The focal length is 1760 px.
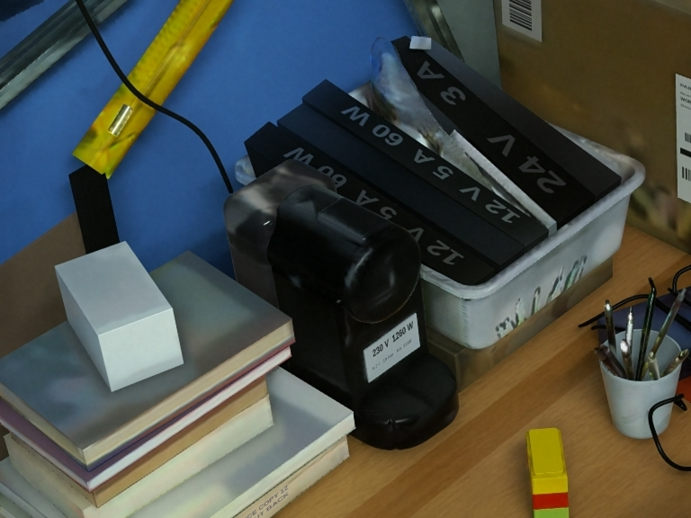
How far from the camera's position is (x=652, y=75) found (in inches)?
70.49

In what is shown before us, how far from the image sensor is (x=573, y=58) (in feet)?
6.141

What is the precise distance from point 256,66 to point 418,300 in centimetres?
50.2

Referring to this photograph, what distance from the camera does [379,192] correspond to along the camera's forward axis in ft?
5.827

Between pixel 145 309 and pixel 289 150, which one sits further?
pixel 289 150

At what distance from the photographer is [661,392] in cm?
163.5

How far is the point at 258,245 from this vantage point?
1669mm

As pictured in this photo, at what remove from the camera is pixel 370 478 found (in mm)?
1677

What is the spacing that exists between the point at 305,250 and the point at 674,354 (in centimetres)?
36.4

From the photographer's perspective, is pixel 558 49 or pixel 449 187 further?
pixel 558 49

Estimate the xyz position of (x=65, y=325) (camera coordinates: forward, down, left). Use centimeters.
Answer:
(163.6, 6.2, 26.1)

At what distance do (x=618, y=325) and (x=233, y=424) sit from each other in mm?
411

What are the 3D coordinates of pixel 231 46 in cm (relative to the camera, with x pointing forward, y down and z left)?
(204.0, -24.7, 13.2)

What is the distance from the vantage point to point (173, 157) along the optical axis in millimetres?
2041

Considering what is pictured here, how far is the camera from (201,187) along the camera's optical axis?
6.866 feet

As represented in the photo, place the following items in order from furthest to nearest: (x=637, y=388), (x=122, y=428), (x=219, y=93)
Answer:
(x=219, y=93), (x=637, y=388), (x=122, y=428)

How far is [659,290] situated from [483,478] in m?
0.331
